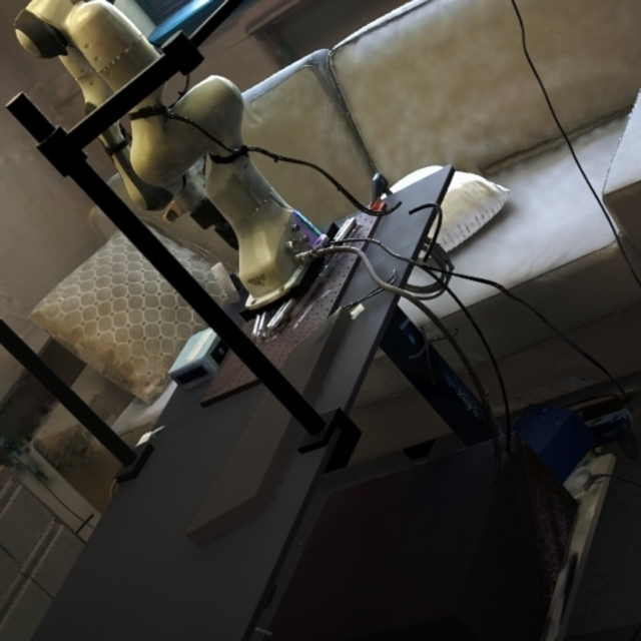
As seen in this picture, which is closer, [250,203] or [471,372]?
[471,372]

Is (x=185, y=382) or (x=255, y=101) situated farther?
(x=255, y=101)

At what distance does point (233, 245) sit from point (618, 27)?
103.8 centimetres

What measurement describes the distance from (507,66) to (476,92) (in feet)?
0.373

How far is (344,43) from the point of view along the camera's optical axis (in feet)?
12.273

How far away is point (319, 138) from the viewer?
3.841m

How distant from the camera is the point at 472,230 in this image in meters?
3.274

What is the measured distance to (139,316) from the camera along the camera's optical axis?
3946 millimetres

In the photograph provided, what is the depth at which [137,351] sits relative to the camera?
12.819ft

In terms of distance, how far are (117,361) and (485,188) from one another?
48.74 inches

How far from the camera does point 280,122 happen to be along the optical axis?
3880mm

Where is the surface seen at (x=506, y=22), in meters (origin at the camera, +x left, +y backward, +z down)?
(-0.452, -3.408, -0.725)

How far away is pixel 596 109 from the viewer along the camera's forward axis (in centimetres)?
334.7

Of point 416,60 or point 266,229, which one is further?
point 416,60

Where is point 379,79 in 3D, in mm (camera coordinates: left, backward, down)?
(-154, -3678, -633)

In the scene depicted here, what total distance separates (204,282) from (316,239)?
131.1cm

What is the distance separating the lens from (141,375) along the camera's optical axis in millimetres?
3894
